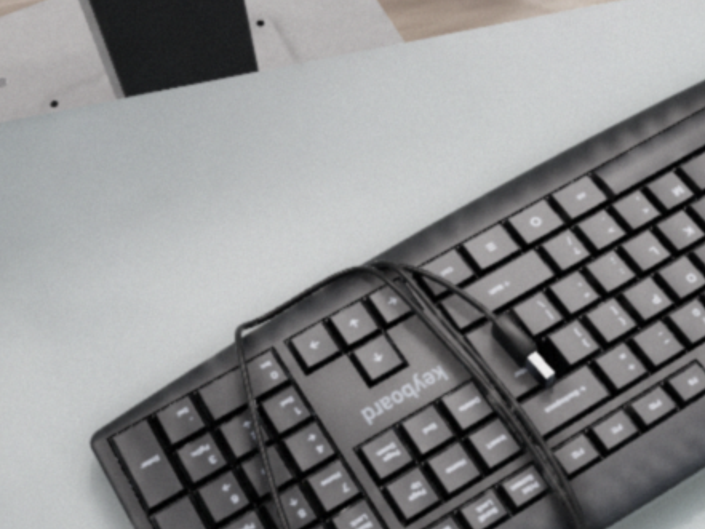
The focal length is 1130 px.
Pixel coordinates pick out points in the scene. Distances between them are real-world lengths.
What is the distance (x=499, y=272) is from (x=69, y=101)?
81.0cm

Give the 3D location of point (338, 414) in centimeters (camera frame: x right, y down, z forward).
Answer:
(-0.6, 6.1, 45.8)

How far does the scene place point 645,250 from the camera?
0.485m

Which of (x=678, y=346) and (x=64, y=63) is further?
(x=64, y=63)

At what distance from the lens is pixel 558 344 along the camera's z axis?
464mm

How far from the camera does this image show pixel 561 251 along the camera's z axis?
48.7 centimetres

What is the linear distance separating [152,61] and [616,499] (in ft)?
2.072

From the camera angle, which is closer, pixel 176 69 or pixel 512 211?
pixel 512 211

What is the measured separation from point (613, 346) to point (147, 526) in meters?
0.202

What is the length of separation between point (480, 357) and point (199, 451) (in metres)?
0.119

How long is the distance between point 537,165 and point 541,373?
0.391ft

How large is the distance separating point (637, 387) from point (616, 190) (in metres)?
0.096

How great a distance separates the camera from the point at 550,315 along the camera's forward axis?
0.471m

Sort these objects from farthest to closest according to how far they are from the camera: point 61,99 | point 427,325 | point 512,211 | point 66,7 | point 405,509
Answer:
point 66,7 > point 61,99 > point 512,211 > point 427,325 > point 405,509

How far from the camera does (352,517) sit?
0.433m

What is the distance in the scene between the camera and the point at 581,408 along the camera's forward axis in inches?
17.66

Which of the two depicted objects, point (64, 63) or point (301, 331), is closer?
point (301, 331)

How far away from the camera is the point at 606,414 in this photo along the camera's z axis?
450 mm

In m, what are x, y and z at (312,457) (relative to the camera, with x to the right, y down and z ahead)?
(-0.016, 0.077, 0.447)

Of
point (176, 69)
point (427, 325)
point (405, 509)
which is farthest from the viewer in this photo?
point (176, 69)

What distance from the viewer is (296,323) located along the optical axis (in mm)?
482

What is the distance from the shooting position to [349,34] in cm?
122.8

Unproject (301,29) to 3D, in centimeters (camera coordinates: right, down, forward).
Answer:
(-5.6, -25.7, 123.5)
